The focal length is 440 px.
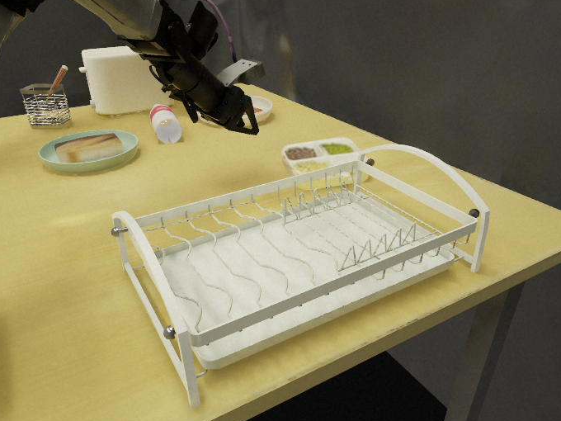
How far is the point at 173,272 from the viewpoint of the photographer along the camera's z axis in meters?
0.567

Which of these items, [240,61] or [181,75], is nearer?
[181,75]

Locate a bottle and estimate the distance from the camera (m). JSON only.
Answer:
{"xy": [169, 124], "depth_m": 1.005}

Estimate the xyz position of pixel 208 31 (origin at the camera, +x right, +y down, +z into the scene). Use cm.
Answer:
(-11.5, -28.5, 70.6)

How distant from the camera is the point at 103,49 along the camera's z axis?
1.199 meters

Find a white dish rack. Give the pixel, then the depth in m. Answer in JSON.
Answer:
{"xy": [445, 209], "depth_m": 0.599}

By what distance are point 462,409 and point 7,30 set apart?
992 millimetres

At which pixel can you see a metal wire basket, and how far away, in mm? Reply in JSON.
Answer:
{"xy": [41, 124], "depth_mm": 1164}

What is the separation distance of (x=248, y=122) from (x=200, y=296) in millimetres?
683

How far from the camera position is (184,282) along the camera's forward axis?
0.549m

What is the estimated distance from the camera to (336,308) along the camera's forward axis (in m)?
0.507

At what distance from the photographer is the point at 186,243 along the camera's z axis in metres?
0.611

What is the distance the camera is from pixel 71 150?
910 mm

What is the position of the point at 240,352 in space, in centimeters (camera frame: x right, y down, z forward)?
(-4.0, 14.3, 43.8)

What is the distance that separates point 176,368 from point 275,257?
21.1 centimetres

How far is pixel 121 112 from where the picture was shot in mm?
1220

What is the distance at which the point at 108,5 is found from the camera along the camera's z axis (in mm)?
523

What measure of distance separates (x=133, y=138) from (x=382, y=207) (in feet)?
1.975

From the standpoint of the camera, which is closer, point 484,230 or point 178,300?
point 178,300

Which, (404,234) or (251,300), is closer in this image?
(251,300)
